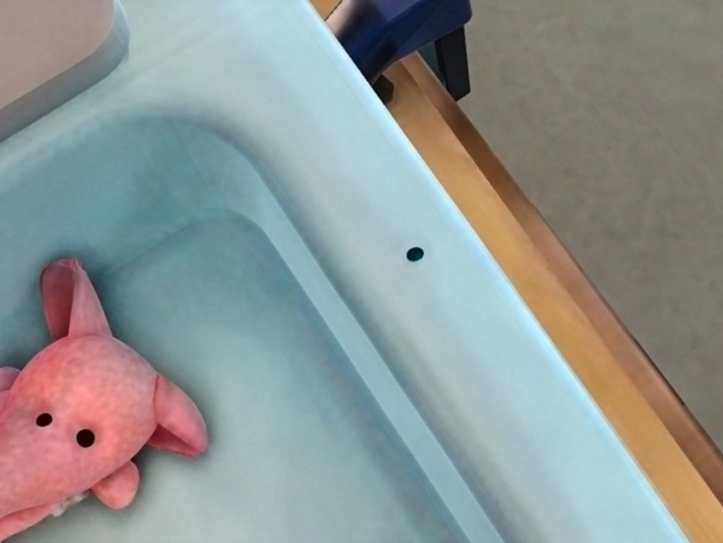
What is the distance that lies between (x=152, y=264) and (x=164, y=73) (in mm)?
63

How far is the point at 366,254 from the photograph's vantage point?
17.7 cm

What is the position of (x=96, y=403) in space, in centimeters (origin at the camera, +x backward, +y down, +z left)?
(-20.0, 2.9, 5.9)

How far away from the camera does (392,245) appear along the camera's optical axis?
177mm

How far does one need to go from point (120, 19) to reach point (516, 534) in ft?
0.42

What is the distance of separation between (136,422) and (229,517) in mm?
36

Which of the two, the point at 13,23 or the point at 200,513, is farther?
the point at 200,513

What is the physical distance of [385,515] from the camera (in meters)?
0.22

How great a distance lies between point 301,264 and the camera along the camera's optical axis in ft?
0.67

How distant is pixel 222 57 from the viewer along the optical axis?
0.612 feet

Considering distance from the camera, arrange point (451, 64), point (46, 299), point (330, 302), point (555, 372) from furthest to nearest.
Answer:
point (451, 64)
point (46, 299)
point (330, 302)
point (555, 372)

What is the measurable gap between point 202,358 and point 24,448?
5.1 cm

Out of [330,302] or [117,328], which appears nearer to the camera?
[330,302]

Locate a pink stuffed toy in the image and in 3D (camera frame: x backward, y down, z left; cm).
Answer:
(110, 390), at (-20.2, 2.7, 5.6)

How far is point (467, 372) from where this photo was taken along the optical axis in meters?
0.17

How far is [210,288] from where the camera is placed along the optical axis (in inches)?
9.16

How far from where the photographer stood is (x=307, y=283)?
21.4 cm

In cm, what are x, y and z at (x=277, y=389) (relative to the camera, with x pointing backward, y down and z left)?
(-22.7, 3.0, 2.1)
